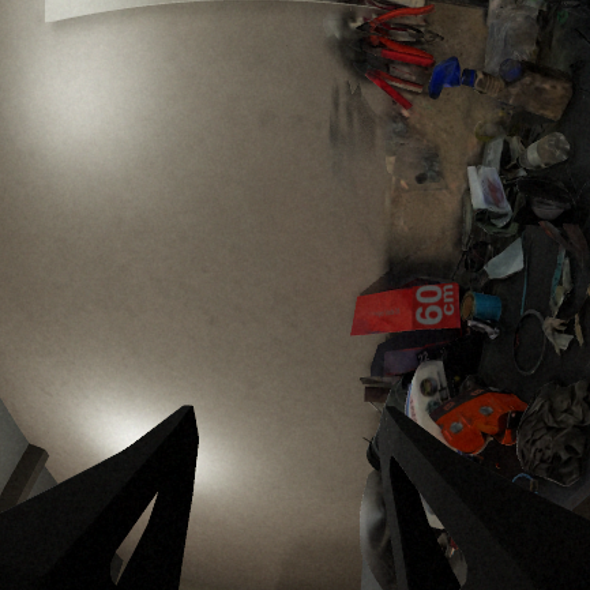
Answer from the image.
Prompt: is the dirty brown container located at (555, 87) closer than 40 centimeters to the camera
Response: no

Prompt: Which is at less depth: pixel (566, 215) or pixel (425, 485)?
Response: pixel (425, 485)

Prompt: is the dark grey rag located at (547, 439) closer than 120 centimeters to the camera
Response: yes

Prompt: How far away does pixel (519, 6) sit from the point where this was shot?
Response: approximately 60.0 centimeters

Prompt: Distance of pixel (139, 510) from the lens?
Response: approximately 6.6 centimeters

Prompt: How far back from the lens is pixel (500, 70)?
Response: approximately 56.7 centimeters

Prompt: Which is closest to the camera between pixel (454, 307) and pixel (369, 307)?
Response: pixel (454, 307)

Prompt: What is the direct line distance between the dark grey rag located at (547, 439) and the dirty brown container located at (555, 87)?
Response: approximately 57.2 centimeters

